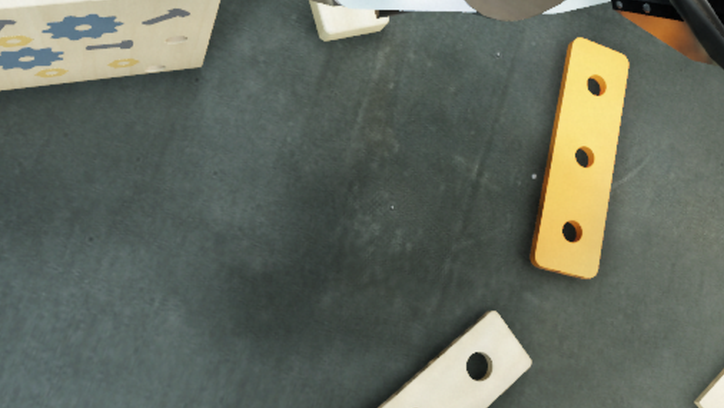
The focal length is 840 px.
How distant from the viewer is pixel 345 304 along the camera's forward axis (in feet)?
1.136

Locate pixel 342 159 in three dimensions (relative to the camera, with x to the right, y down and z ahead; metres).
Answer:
(-0.008, -0.019, 0.355)

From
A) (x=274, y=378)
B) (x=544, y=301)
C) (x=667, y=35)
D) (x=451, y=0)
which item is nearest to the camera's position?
(x=667, y=35)

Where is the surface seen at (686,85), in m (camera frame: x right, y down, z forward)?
(0.161, -0.059, 0.408)

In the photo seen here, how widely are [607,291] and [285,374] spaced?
0.495ft

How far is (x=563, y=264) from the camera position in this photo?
1.208ft

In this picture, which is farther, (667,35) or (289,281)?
(289,281)

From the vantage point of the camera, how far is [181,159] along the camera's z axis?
1.106 ft

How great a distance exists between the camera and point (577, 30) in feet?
1.298

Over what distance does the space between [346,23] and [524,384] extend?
172 mm

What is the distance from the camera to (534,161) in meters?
0.379

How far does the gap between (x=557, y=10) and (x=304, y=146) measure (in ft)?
0.522

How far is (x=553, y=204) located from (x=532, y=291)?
4.0 cm

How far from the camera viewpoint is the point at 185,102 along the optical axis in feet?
1.118

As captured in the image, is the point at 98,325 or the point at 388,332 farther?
the point at 388,332

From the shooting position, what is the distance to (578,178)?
377 mm

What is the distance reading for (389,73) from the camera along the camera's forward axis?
36.6 cm

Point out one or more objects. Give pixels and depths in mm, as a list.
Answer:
- wooden toolbox (57, 13): 256 mm
- yellow-orange board (591, 185): 378 mm
